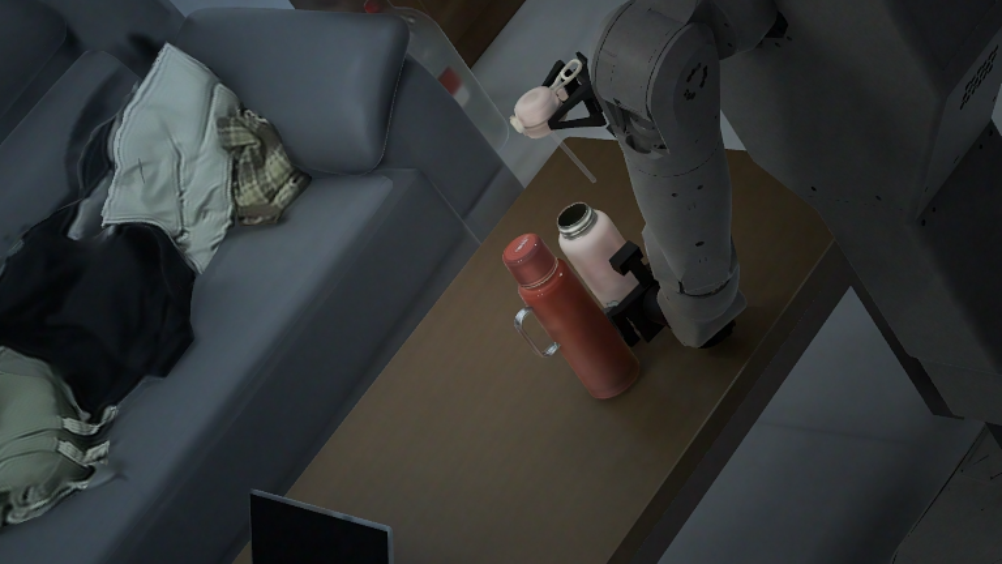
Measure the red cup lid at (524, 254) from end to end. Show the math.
Actual size: about 7.5 cm
Edge pixels: (514, 239), (544, 281)
Apparent size = sqrt((544 - 514)^2 + (281 - 239)^2) = 52 px
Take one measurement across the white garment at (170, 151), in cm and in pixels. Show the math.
Actual size: about 23.9 cm
Edge pixels: (119, 127), (238, 184)
Apparent size = sqrt((238 - 119)^2 + (184 - 127)^2) = 132 px
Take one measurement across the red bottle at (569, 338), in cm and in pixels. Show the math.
Actual size: about 10.4 cm
Edge pixels: (544, 357), (604, 314)
Apparent size = sqrt((604 - 544)^2 + (357 - 314)^2) = 74 px
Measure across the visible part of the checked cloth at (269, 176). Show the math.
Actual size: about 19.9 cm
Edge pixels: (260, 116), (277, 221)
Apparent size = sqrt((277 - 260)^2 + (221 - 116)^2) = 106 px
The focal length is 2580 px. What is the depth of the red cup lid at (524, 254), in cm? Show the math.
Distance = focal length * actual size / apparent size = 2580 * 7.5 / 52 = 372.1 cm
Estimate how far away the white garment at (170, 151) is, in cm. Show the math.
Distance = focal length * actual size / apparent size = 2580 * 23.9 / 132 = 467.1 cm
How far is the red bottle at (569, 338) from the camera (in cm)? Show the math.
Distance = focal length * actual size / apparent size = 2580 * 10.4 / 74 = 362.6 cm
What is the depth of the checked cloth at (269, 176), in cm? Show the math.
Distance = focal length * actual size / apparent size = 2580 * 19.9 / 106 = 484.4 cm
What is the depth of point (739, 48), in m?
2.84
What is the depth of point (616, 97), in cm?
279.5
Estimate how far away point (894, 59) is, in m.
2.75
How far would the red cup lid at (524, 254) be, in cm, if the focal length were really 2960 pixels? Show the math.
Distance = focal length * actual size / apparent size = 2960 * 7.5 / 52 = 426.9 cm
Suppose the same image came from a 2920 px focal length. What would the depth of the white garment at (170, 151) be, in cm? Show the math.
Distance = focal length * actual size / apparent size = 2920 * 23.9 / 132 = 528.7 cm
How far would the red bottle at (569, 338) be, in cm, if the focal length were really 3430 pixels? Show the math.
Distance = focal length * actual size / apparent size = 3430 * 10.4 / 74 = 482.1 cm
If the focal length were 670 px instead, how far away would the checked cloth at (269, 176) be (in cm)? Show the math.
Distance = focal length * actual size / apparent size = 670 * 19.9 / 106 = 125.8 cm
